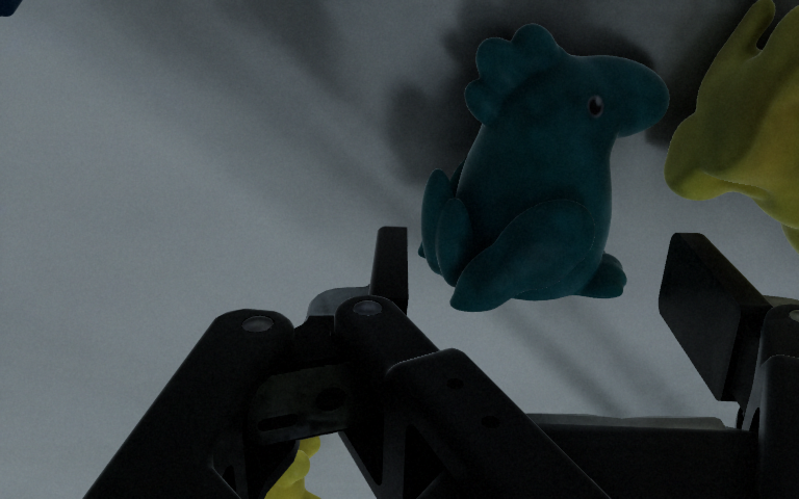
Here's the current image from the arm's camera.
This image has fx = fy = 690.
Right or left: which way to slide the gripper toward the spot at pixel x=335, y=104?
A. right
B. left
B.

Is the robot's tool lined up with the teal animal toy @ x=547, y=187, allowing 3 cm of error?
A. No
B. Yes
B.

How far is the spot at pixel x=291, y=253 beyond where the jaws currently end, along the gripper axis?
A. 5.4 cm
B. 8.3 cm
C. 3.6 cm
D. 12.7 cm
B.

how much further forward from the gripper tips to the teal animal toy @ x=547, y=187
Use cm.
1.0 cm.

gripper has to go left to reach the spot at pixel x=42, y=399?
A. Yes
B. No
A.

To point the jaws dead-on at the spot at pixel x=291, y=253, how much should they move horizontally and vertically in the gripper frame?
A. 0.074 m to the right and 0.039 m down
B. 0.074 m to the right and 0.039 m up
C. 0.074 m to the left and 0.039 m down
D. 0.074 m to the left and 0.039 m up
C.

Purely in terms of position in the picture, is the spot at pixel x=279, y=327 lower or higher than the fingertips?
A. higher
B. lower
B.

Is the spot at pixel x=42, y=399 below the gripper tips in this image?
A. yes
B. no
A.

